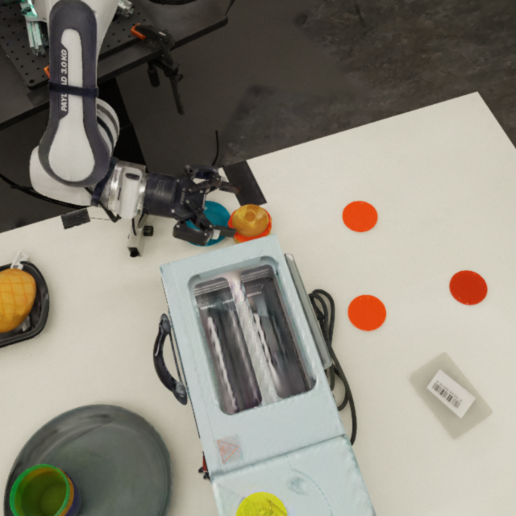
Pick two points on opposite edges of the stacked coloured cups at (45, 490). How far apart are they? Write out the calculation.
Physical size ≈ 8.1 cm
Edges: (11, 490), (69, 490)
Apparent size = 69 - 11 = 58 px
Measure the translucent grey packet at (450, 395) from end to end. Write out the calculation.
Physical size ≈ 12.0 cm
Edges: (426, 363), (473, 426)
Apparent size = √((473 - 426)² + (426 - 363)²) = 79 px
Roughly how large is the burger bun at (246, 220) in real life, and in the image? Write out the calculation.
Physical size ≈ 6.4 cm
Edges: (232, 220), (268, 220)
Apparent size = 268 - 232 = 36 px
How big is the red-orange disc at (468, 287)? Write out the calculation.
Physical size ≈ 6.8 cm
Edges: (450, 279), (486, 296)
Apparent size = √((486 - 450)² + (296 - 279)²) = 40 px
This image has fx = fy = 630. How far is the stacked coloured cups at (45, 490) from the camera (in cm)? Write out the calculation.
Depth = focal length · physical size / apparent size = 630 · 8.1 / 58 = 88.0 cm
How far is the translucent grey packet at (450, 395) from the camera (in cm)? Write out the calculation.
Depth = focal length · physical size / apparent size = 630 · 12.0 / 79 = 95.7 cm
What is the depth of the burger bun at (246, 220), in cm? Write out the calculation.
Depth = focal length · physical size / apparent size = 630 · 6.4 / 36 = 112.0 cm
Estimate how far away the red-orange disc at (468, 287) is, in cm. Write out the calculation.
Depth = focal length · physical size / apparent size = 630 · 6.8 / 40 = 107.1 cm
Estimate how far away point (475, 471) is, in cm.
97.9
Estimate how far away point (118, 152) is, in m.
1.687
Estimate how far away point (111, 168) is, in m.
1.027
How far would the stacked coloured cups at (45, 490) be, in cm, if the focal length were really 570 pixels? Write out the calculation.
Depth = focal length · physical size / apparent size = 570 · 8.1 / 58 = 79.6 cm
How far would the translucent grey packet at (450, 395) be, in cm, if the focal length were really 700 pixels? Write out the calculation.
Depth = focal length · physical size / apparent size = 700 · 12.0 / 79 = 106.3 cm
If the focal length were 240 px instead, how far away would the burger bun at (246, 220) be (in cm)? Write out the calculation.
Depth = focal length · physical size / apparent size = 240 · 6.4 / 36 = 42.7 cm
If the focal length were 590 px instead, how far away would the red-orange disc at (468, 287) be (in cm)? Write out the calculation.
Depth = focal length · physical size / apparent size = 590 · 6.8 / 40 = 100.3 cm
